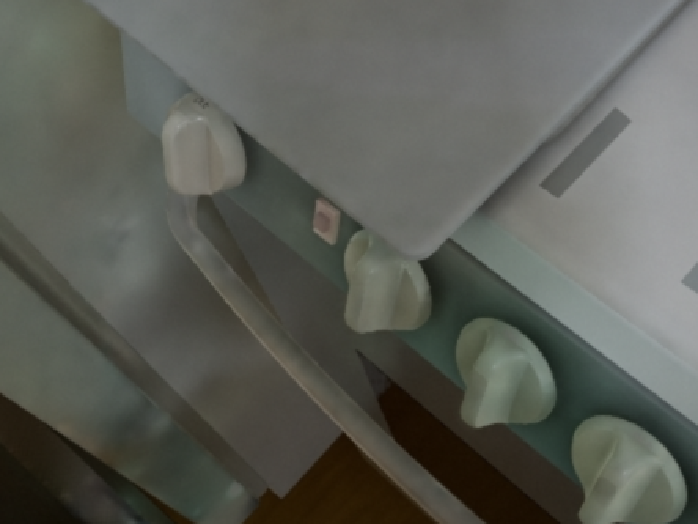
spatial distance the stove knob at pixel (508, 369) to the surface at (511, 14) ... 15.7 cm
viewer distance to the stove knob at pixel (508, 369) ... 38.2 cm
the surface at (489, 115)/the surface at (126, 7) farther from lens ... the surface at (126, 7)
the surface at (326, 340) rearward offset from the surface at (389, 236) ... 37.6 cm
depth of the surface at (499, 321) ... 39.1 cm
